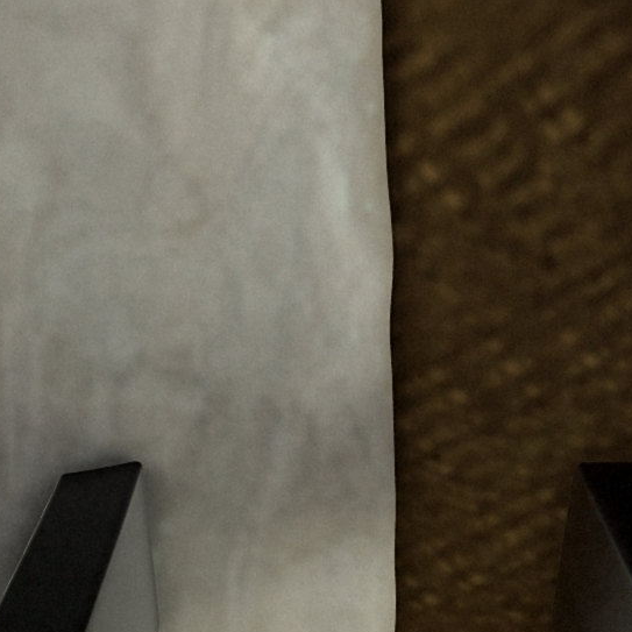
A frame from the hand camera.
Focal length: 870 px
Input: Depth estimate for the spot at (625, 140), please.
(A) 54 mm
(B) 33 mm
(C) 89 mm
Output: (C) 89 mm
Input: How far are the spot at (210, 151) and the spot at (602, 19) from each other?
(A) 42 mm
(B) 23 mm
(C) 75 mm
(D) 13 mm
Output: (A) 42 mm
Input: Q: distance between the spot at (505, 440) and the spot at (563, 190)?
(A) 50 mm
(B) 29 mm
Output: (B) 29 mm
Input: Tell me which of the spot at (210, 151) and the spot at (505, 440) sits nearer to the lens.
(A) the spot at (210, 151)
(B) the spot at (505, 440)
Output: (A) the spot at (210, 151)
